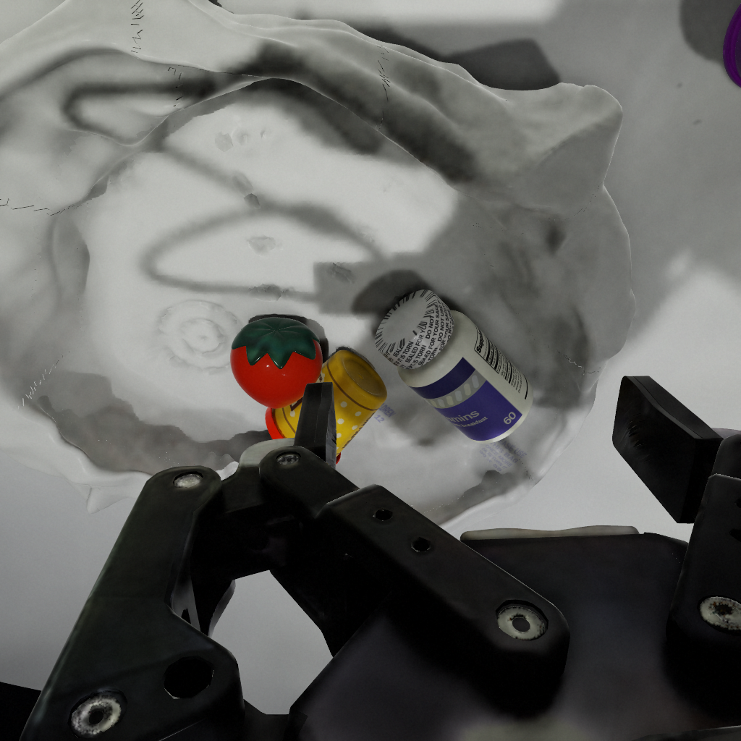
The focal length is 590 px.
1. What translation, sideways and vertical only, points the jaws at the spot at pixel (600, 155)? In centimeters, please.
5.6 centimetres to the right, then 6.2 centimetres up
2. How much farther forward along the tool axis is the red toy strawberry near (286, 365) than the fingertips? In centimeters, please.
10.8 centimetres
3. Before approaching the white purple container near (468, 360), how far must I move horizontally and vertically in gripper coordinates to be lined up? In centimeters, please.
2.2 centimetres to the right, then 3.4 centimetres down
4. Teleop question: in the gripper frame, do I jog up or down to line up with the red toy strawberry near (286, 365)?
down
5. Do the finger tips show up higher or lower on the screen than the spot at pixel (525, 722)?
higher
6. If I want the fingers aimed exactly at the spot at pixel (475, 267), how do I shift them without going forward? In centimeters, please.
2.8 centimetres to the right, then 0.5 centimetres up
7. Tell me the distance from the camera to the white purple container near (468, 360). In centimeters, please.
28.7 centimetres
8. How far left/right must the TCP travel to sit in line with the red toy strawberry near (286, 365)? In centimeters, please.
6.6 centimetres to the left
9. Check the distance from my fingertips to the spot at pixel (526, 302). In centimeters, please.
12.5 centimetres
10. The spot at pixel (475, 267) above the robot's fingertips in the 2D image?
yes
